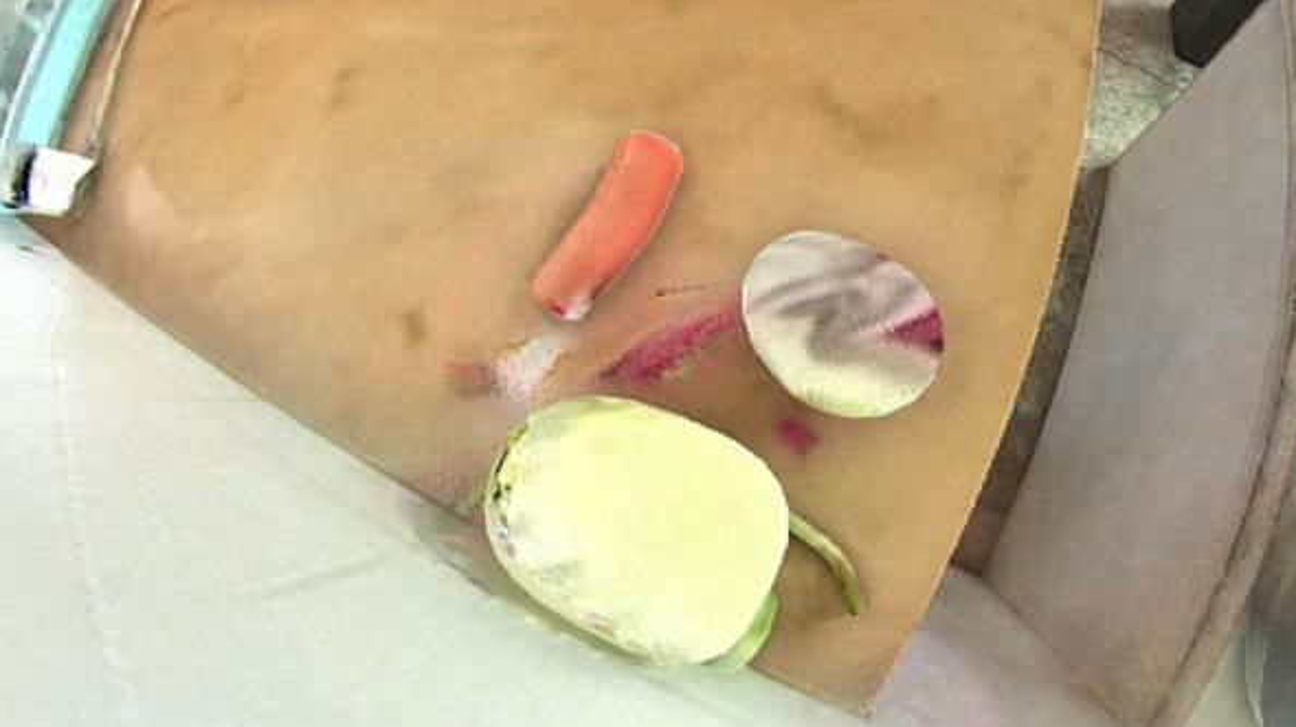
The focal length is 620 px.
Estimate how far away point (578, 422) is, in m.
0.234
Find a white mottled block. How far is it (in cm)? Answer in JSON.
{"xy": [42, 179], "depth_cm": 44.4}
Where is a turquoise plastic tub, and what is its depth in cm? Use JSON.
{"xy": [60, 34], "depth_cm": 48.9}
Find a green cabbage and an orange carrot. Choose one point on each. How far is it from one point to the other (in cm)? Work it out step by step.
Green cabbage: at (664, 561), depth ≈ 21.8 cm
Orange carrot: at (600, 231), depth ≈ 27.4 cm
Gap in the image plane ≈ 14.0 cm
Depth gap = 27.4 − 21.8 = 5.6 cm
Distance = √(gap in the image plane² + depth gap²) = √(14.0² + 5.6²) = 15.1 cm
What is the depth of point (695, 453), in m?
0.227
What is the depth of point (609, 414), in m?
0.237
